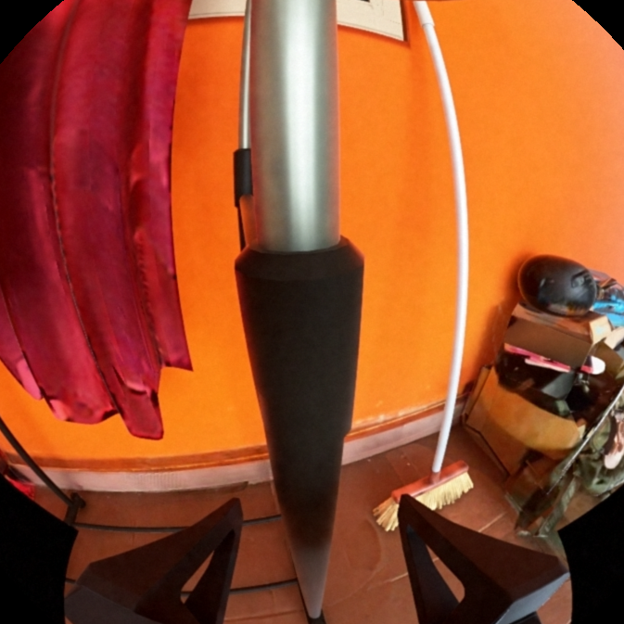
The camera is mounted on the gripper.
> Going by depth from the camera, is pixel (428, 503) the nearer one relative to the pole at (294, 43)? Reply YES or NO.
NO
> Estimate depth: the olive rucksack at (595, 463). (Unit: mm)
334
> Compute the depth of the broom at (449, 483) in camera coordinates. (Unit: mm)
536
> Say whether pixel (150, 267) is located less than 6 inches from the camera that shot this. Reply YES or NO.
NO
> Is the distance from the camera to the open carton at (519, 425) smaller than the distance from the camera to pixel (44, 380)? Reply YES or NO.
NO
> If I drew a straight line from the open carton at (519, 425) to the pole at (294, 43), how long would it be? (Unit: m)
0.837
